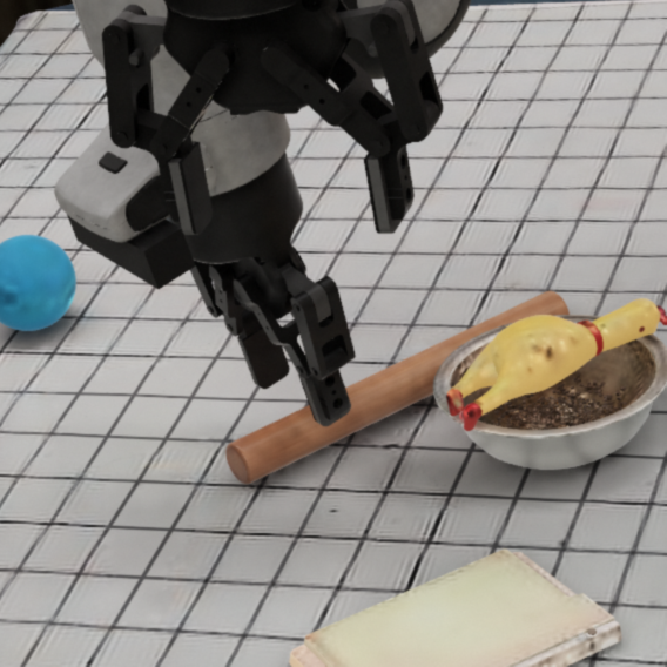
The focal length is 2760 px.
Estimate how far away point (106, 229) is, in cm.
146.8
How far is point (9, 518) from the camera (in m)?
1.61
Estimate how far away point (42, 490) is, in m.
1.63
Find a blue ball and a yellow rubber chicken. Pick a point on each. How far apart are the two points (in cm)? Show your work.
Blue ball: pixel (31, 285), depth: about 177.8 cm
Yellow rubber chicken: pixel (521, 347), depth: about 154.3 cm
Gap across the image: about 29.2 cm
Depth gap = 177.8 - 154.3 = 23.5 cm
Straight-line distance = sqrt(gap across the image^2 + depth gap^2) = sqrt(29.2^2 + 23.5^2) = 37.5 cm
